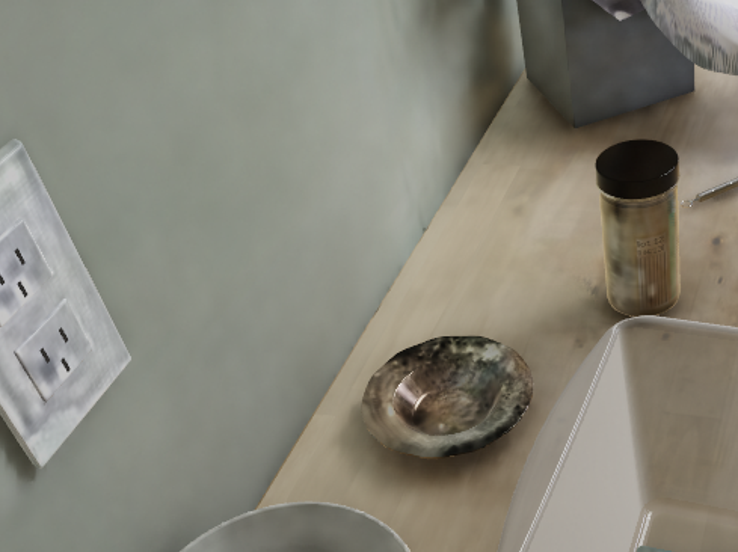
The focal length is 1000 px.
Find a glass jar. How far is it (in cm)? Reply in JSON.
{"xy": [627, 226], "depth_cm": 60.6}
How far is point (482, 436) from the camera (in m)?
0.569
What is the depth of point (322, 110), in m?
0.611
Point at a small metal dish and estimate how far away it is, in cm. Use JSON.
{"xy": [420, 385], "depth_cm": 62.5}
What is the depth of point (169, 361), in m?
0.496
